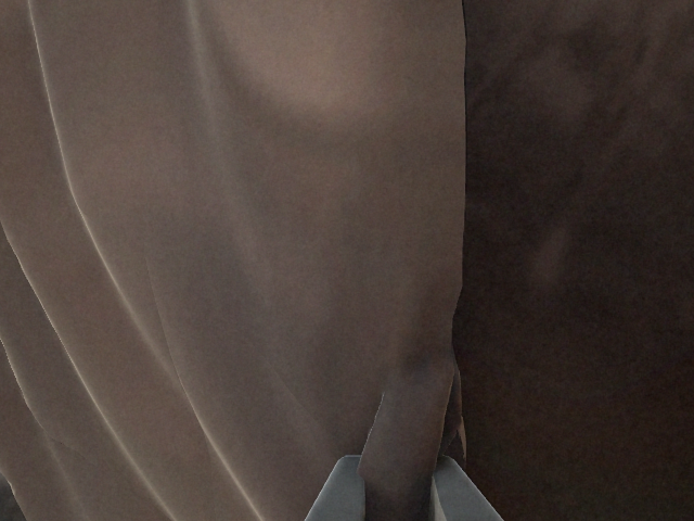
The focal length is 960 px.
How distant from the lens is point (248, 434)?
16.2cm

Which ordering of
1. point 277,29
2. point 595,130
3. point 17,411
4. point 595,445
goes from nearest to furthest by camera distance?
1. point 277,29
2. point 595,130
3. point 595,445
4. point 17,411

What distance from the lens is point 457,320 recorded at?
0.217 metres

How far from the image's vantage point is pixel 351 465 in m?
0.125

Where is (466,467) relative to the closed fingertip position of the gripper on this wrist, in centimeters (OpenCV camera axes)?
(2.2, 1.8, 10.0)

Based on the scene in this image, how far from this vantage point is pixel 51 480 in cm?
29.8

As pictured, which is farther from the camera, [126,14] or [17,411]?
[17,411]

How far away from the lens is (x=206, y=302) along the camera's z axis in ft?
0.522

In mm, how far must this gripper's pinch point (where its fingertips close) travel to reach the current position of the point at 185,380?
63

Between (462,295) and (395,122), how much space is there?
103mm

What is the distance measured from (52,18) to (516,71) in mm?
91

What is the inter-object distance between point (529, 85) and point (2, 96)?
0.112 meters

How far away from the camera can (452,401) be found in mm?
128

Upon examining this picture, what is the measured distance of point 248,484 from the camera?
176 millimetres

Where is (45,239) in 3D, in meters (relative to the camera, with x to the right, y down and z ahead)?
(-0.067, -0.005, 0.215)

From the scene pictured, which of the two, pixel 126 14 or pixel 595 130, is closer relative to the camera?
pixel 126 14

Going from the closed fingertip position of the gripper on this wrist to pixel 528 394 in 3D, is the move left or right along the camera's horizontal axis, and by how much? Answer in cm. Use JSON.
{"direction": "right", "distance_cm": 3.4}

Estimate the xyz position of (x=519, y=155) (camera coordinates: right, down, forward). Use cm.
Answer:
(3.6, -2.2, 20.0)

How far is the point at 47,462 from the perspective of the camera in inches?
11.61

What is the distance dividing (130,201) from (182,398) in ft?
0.158

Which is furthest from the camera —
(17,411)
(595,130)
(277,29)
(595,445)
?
(17,411)

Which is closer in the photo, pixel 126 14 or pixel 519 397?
pixel 126 14

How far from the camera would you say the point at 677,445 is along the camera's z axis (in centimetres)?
20.6

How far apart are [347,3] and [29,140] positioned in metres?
0.115

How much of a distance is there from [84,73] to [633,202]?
108mm

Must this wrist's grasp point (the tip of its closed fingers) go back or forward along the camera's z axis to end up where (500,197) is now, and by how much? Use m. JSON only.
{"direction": "forward", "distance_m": 0.070}

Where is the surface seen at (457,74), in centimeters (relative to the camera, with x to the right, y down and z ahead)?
(1.3, -2.2, 11.4)
